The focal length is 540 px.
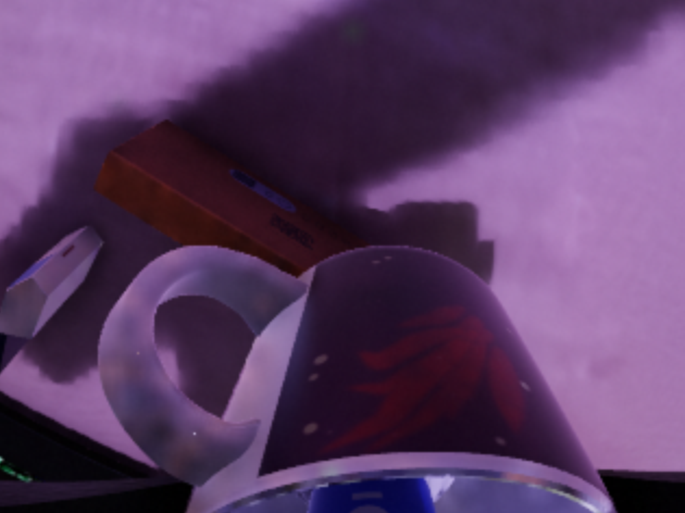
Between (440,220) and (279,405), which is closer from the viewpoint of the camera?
(279,405)

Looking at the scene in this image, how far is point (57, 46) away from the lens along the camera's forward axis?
0.169 m

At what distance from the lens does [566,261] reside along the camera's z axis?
0.200m

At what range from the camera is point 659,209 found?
0.622ft

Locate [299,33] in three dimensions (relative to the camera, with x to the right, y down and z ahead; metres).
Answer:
(-0.015, -0.074, 0.168)

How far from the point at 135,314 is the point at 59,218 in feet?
0.493

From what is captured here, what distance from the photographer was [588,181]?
186 millimetres

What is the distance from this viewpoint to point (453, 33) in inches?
6.54

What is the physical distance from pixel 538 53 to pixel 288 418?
15.2cm

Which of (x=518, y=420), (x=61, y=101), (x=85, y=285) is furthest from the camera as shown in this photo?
(x=85, y=285)

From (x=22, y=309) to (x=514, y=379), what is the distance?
0.158 meters

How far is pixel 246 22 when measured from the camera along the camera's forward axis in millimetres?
166

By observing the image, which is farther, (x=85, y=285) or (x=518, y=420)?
(x=85, y=285)

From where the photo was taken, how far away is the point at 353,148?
0.184 meters

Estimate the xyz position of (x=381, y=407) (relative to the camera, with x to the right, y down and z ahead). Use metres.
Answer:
(0.005, 0.020, 0.070)

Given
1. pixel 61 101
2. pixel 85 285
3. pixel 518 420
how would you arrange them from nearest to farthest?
pixel 518 420 < pixel 61 101 < pixel 85 285

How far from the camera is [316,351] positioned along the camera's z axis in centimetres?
8.9

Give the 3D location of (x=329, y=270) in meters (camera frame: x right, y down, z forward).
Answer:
(-0.003, 0.003, 0.120)

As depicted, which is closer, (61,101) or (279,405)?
(279,405)

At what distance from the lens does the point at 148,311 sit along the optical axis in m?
0.078

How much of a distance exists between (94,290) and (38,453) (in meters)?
0.105

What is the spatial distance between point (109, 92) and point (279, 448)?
0.517 ft

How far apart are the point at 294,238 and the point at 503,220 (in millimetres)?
81
